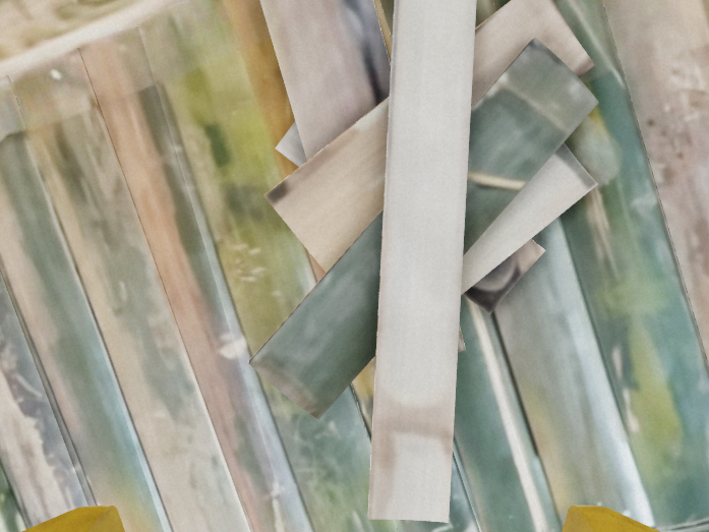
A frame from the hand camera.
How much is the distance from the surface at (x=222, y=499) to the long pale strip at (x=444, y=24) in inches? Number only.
12.0

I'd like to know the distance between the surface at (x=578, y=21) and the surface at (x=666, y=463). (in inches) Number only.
9.8

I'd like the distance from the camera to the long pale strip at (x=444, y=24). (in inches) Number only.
11.8

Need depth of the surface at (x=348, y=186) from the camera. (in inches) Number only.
12.4

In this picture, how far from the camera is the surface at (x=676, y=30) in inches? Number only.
12.5

